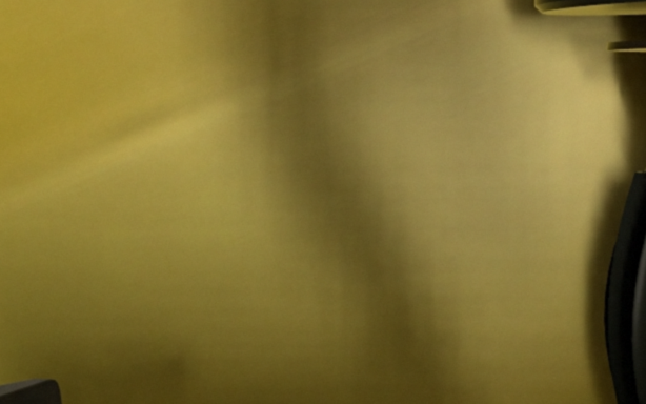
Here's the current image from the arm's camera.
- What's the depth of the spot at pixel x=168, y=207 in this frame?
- 21.7 cm
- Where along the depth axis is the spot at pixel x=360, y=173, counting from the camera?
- 21.5 cm
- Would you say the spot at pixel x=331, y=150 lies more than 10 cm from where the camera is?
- Yes
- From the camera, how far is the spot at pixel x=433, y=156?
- 21.4 cm
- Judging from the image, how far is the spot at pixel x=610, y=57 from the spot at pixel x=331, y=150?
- 5.0 cm
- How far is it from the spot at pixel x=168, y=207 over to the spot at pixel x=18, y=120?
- 2.9 cm
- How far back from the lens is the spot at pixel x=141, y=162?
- 21.7 cm
